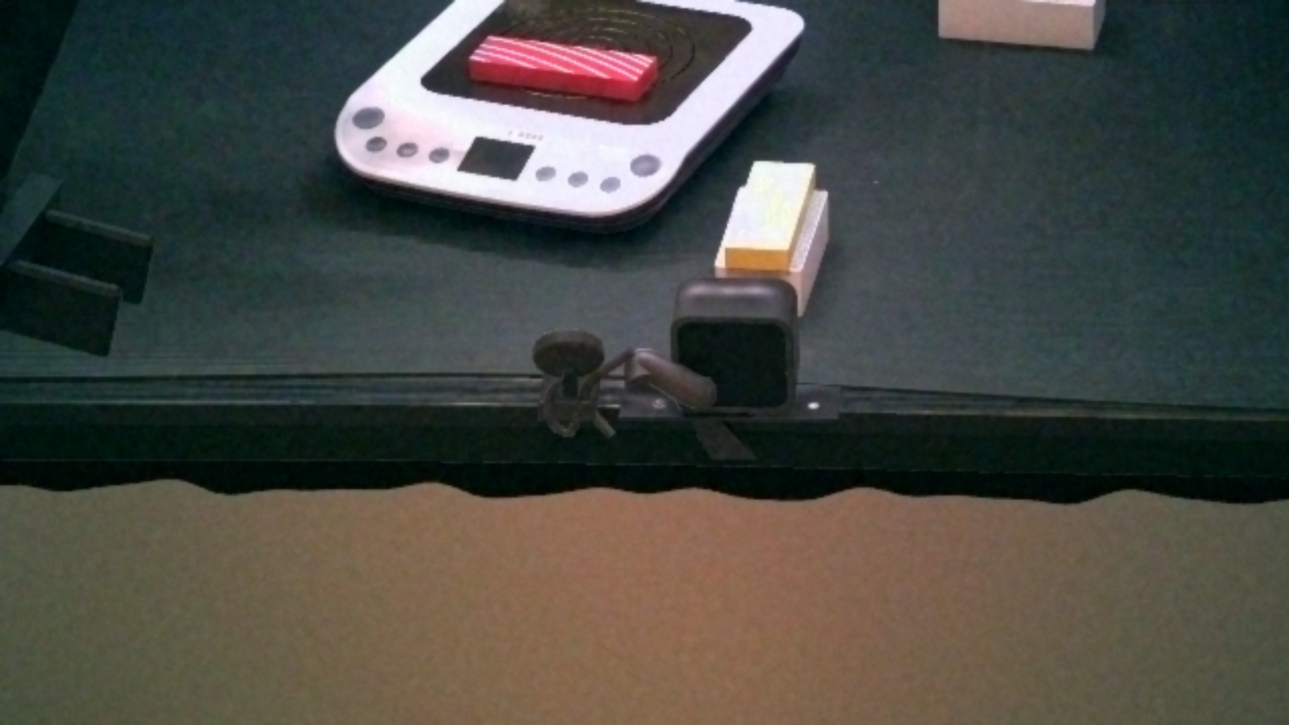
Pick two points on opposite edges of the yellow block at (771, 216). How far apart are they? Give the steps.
True size ~ 2.7 cm
Edge pixels: (739, 206), (801, 226)
Apparent size = sqrt((801 - 739)**2 + (226 - 206)**2) = 65 px
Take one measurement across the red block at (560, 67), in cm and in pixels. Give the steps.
True size ~ 7.9 cm
Edge pixels: (471, 56), (656, 80)
Apparent size = sqrt((656 - 471)**2 + (80 - 56)**2) = 187 px
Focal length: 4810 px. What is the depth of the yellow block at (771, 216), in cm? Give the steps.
Distance from the camera = focal length * true size / apparent size = 4810 * 2.7 / 65 = 199.8 cm
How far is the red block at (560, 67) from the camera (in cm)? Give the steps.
Distance from the camera = focal length * true size / apparent size = 4810 * 7.9 / 187 = 203.2 cm
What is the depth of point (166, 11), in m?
2.176
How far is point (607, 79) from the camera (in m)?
1.999
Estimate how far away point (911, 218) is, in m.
1.975
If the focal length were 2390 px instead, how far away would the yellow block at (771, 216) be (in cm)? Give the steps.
Distance from the camera = focal length * true size / apparent size = 2390 * 2.7 / 65 = 99.3 cm
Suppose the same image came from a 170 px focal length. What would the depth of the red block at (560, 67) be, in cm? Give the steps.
Distance from the camera = focal length * true size / apparent size = 170 * 7.9 / 187 = 7.2 cm
